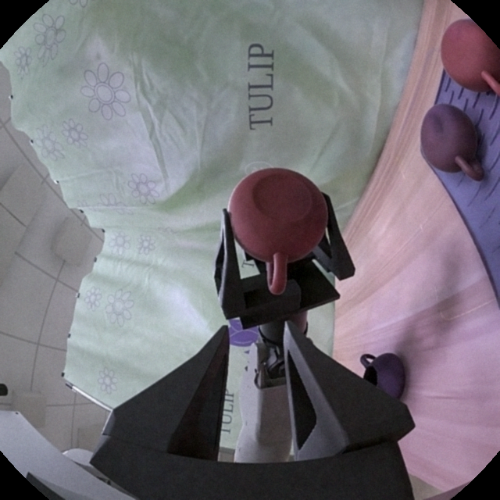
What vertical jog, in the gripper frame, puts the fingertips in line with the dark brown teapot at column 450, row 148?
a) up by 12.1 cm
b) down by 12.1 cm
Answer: a
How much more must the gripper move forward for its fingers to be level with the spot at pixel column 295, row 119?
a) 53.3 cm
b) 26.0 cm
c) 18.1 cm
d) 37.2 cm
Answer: d
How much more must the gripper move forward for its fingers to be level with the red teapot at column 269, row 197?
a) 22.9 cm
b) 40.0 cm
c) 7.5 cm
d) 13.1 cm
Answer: c
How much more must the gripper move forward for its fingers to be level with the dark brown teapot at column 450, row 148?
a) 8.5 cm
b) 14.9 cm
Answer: a
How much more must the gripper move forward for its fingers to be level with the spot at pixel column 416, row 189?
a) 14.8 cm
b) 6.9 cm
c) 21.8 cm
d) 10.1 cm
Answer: c
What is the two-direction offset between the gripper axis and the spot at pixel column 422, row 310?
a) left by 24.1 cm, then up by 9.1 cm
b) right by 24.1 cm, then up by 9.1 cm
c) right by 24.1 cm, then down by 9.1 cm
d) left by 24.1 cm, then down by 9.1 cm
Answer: c
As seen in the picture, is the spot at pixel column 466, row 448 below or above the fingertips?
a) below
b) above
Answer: a
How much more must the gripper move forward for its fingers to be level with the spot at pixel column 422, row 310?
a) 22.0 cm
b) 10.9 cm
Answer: b
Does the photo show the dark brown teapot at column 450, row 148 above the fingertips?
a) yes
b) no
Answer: a
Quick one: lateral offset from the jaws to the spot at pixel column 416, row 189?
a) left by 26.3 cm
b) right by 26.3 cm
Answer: b
